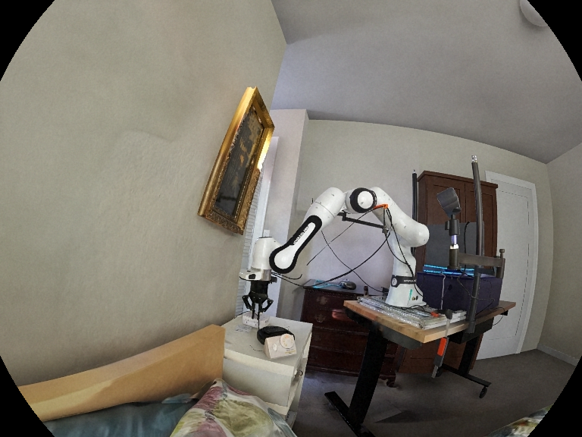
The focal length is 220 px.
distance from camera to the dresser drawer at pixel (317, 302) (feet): 5.1
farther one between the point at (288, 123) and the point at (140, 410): point at (288, 123)
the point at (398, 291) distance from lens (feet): 2.9
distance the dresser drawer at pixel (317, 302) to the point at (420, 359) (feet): 3.8
